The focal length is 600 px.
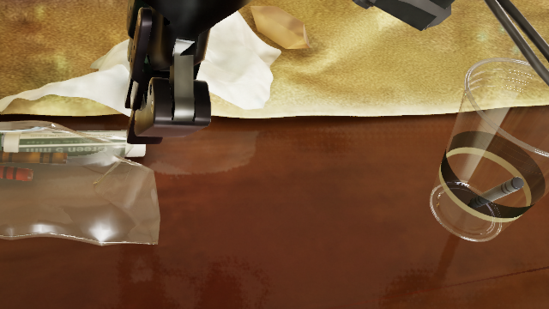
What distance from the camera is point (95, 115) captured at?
1.440 feet

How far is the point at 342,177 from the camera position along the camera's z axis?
0.453 metres

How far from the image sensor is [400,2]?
9.57 inches

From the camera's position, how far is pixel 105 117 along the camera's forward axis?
446 millimetres

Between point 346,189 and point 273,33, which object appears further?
point 273,33

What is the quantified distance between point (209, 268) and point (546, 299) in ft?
0.764

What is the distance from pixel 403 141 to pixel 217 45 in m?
0.172

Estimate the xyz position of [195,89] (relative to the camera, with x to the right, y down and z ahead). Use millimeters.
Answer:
(-37, -30, 280)

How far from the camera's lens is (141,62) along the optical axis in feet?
0.992

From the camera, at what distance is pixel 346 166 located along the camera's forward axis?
1.514ft

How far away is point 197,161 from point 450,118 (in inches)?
9.41

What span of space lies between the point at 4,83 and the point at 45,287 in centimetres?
17.1

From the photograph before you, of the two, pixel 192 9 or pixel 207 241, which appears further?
pixel 207 241

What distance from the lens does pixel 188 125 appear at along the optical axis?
27.8cm

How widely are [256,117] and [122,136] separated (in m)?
0.110

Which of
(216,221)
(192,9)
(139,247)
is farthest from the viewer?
(216,221)

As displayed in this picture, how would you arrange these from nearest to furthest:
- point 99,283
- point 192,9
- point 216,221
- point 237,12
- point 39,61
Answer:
point 192,9 → point 99,283 → point 216,221 → point 39,61 → point 237,12

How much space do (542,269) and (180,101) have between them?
0.302 meters

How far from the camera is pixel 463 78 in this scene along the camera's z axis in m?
0.567

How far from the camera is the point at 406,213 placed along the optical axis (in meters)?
0.440

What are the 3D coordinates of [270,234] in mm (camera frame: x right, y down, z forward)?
(-3, 54, 401)

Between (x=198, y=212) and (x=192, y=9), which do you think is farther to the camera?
(x=198, y=212)

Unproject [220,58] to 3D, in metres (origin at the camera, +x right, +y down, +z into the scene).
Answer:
(-0.042, -0.074, 0.458)
